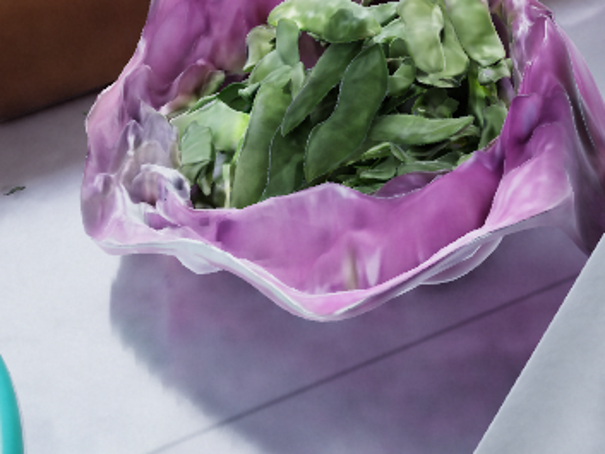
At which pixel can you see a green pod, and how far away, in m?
(326, 14), 0.599 m

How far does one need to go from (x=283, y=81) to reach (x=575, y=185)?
242 millimetres

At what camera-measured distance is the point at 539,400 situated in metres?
0.26

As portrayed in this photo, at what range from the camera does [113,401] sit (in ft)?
1.76

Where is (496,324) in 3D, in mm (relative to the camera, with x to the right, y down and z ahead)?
(127, 64, 529)

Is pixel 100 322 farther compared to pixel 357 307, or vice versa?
pixel 100 322

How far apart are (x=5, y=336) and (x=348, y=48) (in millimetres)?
337

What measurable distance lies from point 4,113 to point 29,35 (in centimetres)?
9.5

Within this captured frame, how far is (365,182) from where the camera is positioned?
55.5cm

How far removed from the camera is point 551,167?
0.41 meters

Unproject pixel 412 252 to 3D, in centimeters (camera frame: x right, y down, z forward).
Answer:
(6.2, 1.4, 45.4)

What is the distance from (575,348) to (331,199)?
22.3 centimetres

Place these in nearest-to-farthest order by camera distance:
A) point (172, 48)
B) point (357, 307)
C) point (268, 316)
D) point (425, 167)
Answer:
point (357, 307) → point (425, 167) → point (268, 316) → point (172, 48)

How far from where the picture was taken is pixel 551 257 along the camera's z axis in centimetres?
56.6

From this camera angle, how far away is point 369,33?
0.56m

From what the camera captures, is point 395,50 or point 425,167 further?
point 395,50

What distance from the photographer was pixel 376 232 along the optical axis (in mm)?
462

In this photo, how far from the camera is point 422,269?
39.1 centimetres
